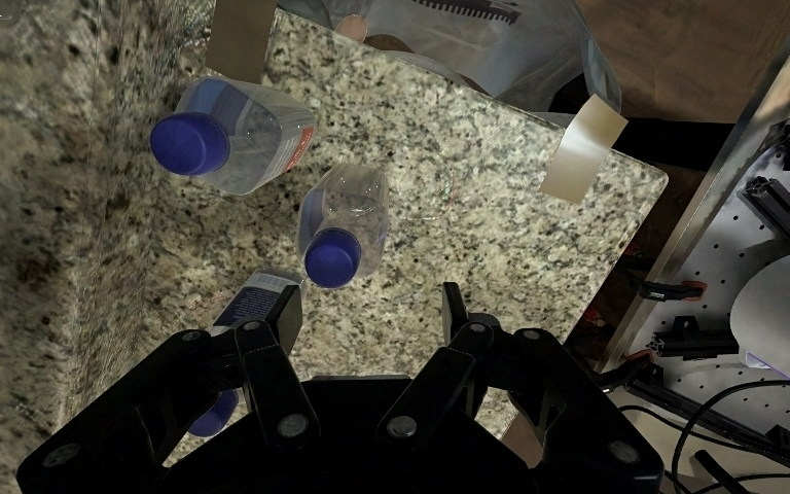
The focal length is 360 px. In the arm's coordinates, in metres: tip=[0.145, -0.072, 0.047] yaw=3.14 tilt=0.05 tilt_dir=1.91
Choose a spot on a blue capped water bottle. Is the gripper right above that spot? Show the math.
Blue capped water bottle: at (359, 200)
Going straight down, the gripper lands at: (376, 252)
Error right in the picture ≈ -0.010 m
Error up in the picture ≈ 0.034 m
Picture right, in the arm's axes = (cos(yaw), sin(yaw)) = (cos(3.14), sin(3.14)) = (-1.000, 0.002)
Picture up, in the arm's axes = (-sin(yaw), cos(yaw)) = (-0.002, -1.000)
Move = error right × picture right + error up × picture up = -0.010 × (-1.000, 0.002) + 0.034 × (-0.002, -1.000) = (0.010, -0.034) m
New position = tip + move = (0.145, -0.072) + (0.010, -0.034) = (0.155, -0.106) m
Length of the move = √(0.010² + (-0.034)²) = 0.035 m
Lined up (within 0.02 m)? 0.035 ≥ 0.02, so no
